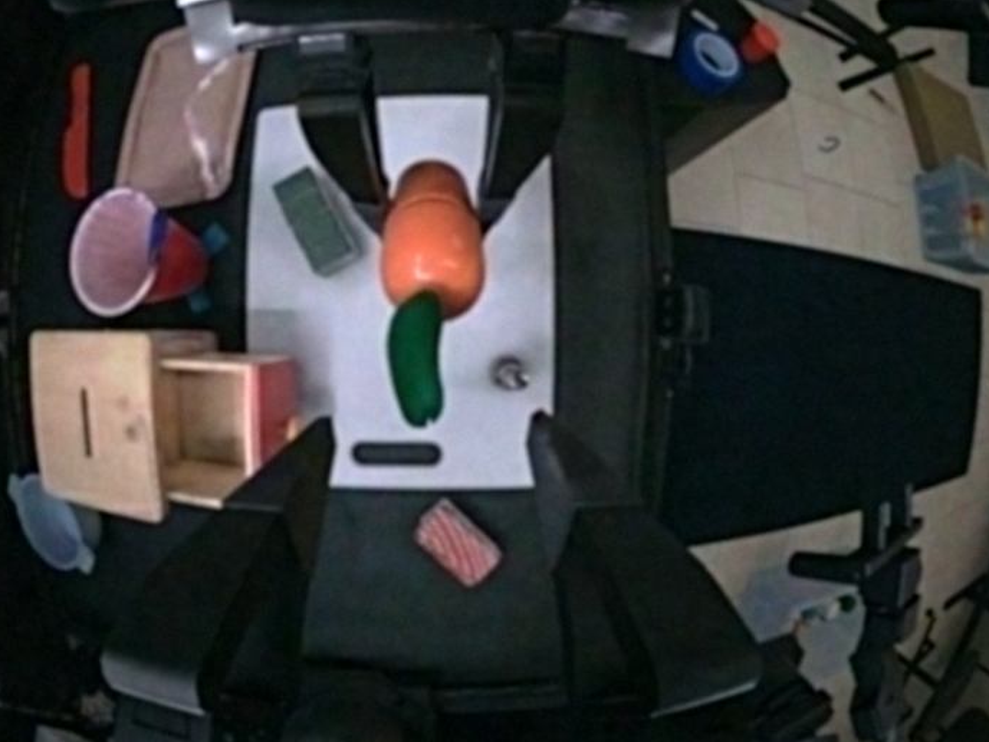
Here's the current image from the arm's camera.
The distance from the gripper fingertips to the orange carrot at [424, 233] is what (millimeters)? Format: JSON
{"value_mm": 66}

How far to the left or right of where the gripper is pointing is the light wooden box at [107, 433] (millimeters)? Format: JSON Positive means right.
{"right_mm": -263}

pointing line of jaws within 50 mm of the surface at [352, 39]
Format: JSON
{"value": false}

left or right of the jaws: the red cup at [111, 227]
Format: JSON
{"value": "left"}

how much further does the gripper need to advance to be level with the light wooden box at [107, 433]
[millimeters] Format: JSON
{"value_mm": 92}

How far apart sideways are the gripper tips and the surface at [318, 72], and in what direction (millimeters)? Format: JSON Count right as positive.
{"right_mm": -34}

